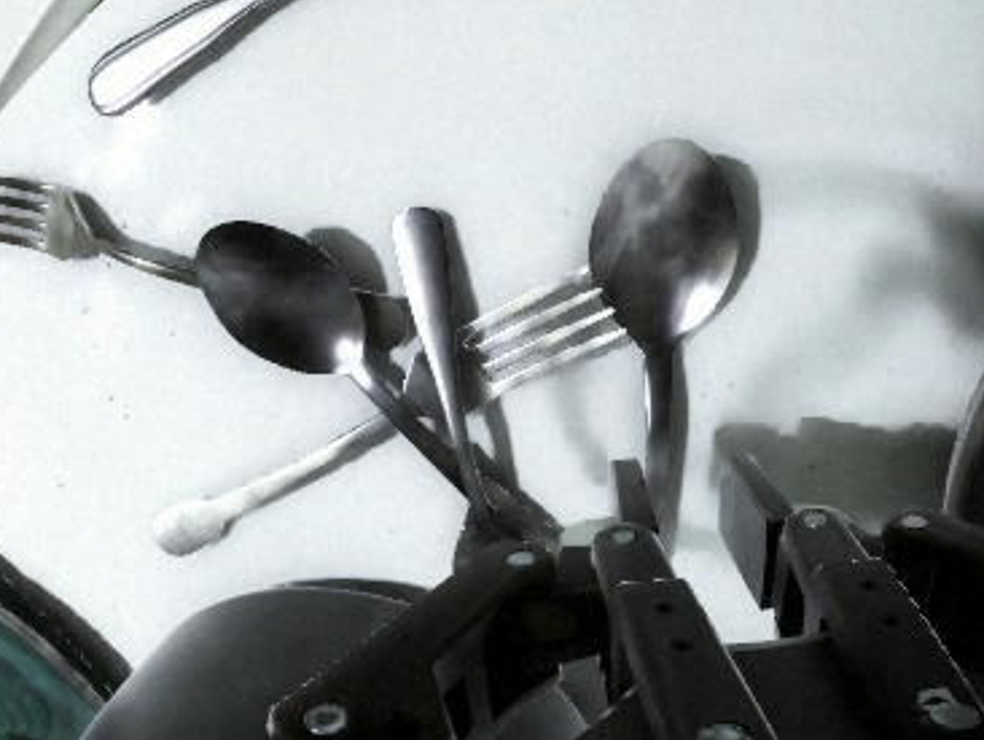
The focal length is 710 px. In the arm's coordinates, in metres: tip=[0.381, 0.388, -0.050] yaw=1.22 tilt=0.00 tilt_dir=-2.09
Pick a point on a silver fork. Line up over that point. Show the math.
Silver fork: at (63, 227)
Going straight down, the gripper lands at: (655, 442)
Offset right in the image ≈ -0.186 m
Offset up in the image ≈ 0.068 m
Image right, in the arm's axes = (cos(yaw), sin(yaw)) = (cos(1.22), sin(1.22)) = (0.344, 0.939)
Image up, in the arm's axes = (-sin(yaw), cos(yaw)) = (-0.939, 0.344)
Move = offset right * image right + offset up * image up = -0.186 * (0.344, 0.939) + 0.068 * (-0.939, 0.344) = (-0.128, -0.151) m
New position = tip + move = (0.381, 0.388) + (-0.128, -0.151) = (0.253, 0.237) m
Distance to move = sqrt((-0.128)^2 + (-0.151)^2) = 0.198 m
Lined up already (within 0.02 m)? 0.198 >= 0.02, so no
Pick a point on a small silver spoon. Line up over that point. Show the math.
Small silver spoon: at (439, 345)
Going straight down, the gripper lands at: (655, 442)
Offset right in the image ≈ -0.060 m
Offset up in the image ≈ 0.030 m
Image right, in the arm's axes = (cos(yaw), sin(yaw)) = (cos(1.22), sin(1.22)) = (0.344, 0.939)
Image up, in the arm's axes = (-sin(yaw), cos(yaw)) = (-0.939, 0.344)
Move = offset right * image right + offset up * image up = -0.060 * (0.344, 0.939) + 0.030 * (-0.939, 0.344) = (-0.049, -0.046) m
New position = tip + move = (0.381, 0.388) + (-0.049, -0.046) = (0.332, 0.342) m
Distance to move = sqrt((-0.049)^2 + (-0.046)^2) = 0.067 m
Lined up already (within 0.02 m)? 0.067 >= 0.02, so no
